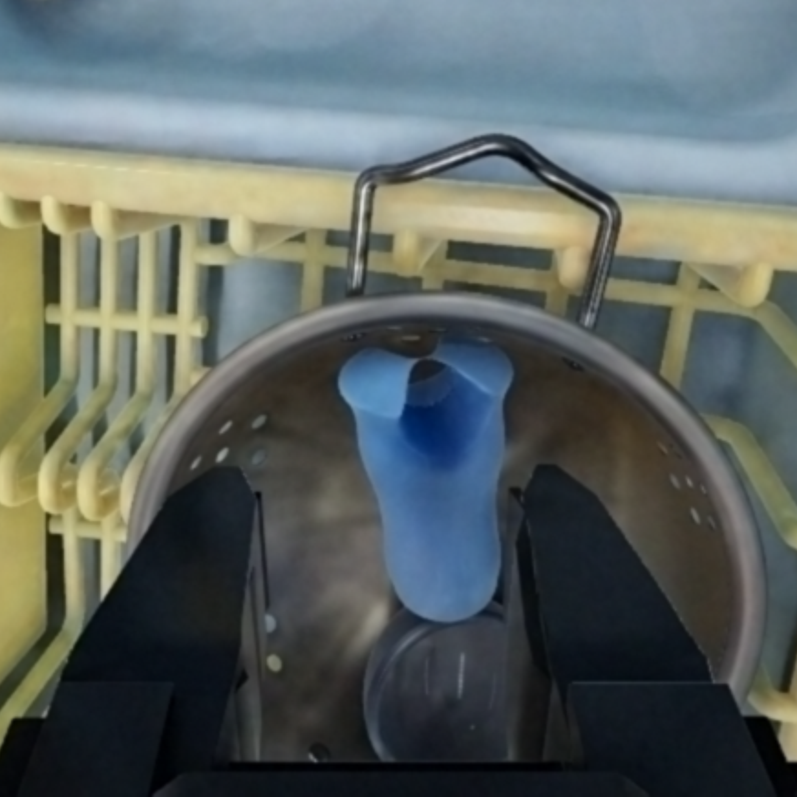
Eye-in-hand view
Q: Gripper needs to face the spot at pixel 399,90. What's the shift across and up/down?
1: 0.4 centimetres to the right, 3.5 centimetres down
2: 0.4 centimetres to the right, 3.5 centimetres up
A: 2
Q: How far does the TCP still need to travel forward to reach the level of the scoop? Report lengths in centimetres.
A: 1.2 centimetres
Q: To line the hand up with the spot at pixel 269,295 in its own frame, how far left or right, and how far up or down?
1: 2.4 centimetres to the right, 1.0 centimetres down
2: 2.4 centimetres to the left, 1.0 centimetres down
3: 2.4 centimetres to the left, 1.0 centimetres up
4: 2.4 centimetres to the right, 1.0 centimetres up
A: 2
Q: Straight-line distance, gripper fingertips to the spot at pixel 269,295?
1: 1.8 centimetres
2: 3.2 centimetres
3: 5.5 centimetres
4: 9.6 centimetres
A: 4
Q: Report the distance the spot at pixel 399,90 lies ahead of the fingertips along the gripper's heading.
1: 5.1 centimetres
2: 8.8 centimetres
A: 2
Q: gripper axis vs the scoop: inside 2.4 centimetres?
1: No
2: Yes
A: 2
